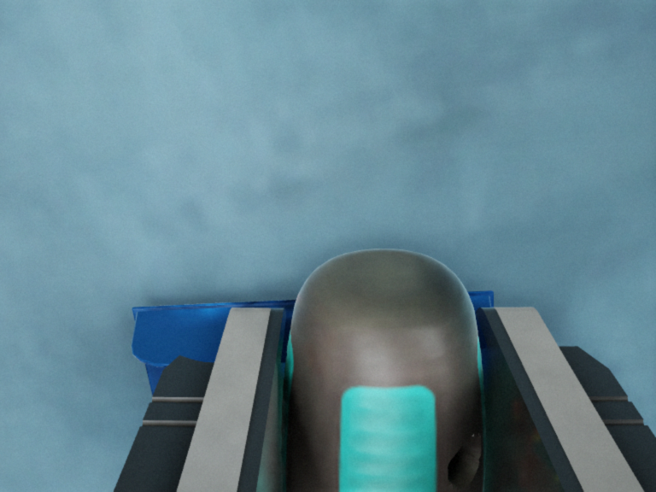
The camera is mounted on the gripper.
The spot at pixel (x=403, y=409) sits 7.1 cm from the camera.
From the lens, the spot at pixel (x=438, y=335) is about 7.0 cm away.
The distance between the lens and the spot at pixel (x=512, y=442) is 7.4 cm.
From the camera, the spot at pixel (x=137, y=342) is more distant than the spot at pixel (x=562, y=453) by 2.5 cm.
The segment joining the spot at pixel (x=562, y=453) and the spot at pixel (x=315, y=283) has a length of 3.0 cm.
